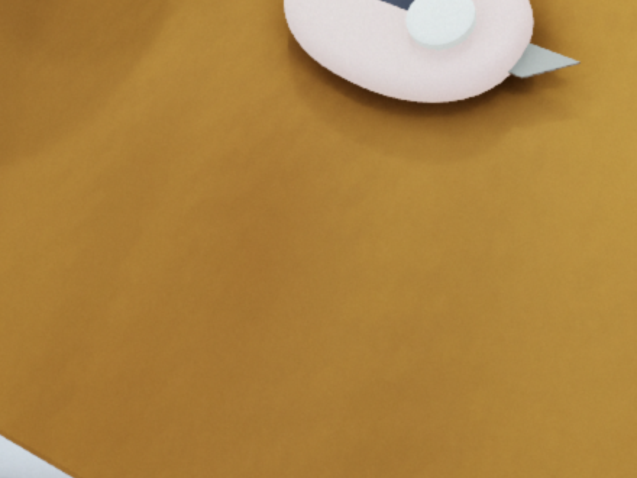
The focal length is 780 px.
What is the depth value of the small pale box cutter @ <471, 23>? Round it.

15 centimeters.

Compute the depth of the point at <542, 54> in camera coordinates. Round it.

15 centimeters.

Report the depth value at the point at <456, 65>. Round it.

15 centimeters.

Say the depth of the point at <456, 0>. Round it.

15 centimeters.

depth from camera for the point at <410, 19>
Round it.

16 centimeters.

